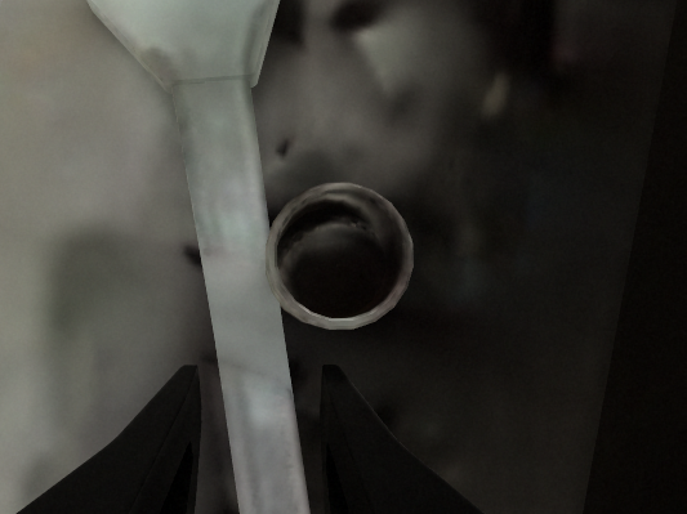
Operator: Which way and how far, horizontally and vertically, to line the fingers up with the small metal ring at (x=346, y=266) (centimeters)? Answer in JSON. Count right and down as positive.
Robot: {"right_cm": 1.7, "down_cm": -2.0}
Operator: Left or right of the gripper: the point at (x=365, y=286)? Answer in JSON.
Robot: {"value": "right"}
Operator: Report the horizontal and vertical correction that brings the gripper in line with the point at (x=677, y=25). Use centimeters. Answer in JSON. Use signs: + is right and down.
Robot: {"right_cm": 8.8, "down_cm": -6.1}
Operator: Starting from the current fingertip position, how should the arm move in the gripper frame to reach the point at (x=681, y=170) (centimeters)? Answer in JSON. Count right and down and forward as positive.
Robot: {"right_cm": 8.0, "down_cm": -4.0, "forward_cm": 1.7}
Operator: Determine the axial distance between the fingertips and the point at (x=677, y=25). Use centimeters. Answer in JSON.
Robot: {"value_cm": 4.6}
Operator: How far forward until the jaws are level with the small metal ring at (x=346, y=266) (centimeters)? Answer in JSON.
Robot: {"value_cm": 1.5}
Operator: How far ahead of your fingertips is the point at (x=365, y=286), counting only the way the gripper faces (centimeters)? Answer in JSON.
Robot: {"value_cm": 1.3}
